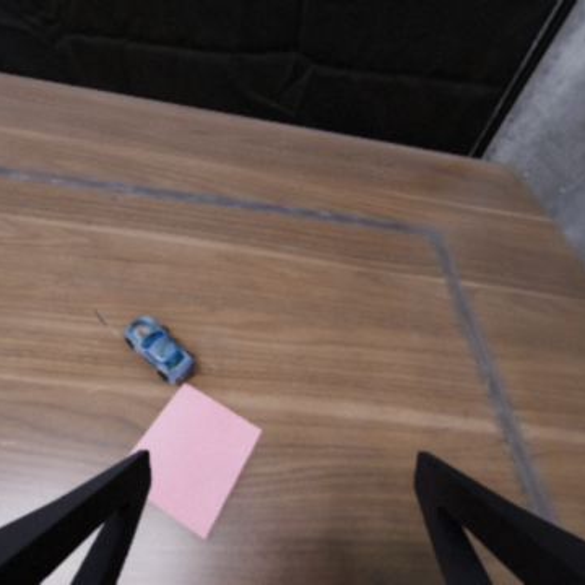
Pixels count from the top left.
Give the straight-line distance between the pink sticky note and the tool tip. Measure in centimeters.
Answer: 15.0 cm.
Measured only along the gripper's pointing direction, how far away from the fingertips is the point at <525, 342> in centimeters?
Answer: 23.3 cm.
How far does the hand need to go straight ahead to be even with the point at <93, 229> in centimeters?
Answer: 26.3 cm.
What direction, left or right, puts the gripper in line with the point at <138, 532>?
Answer: Left.
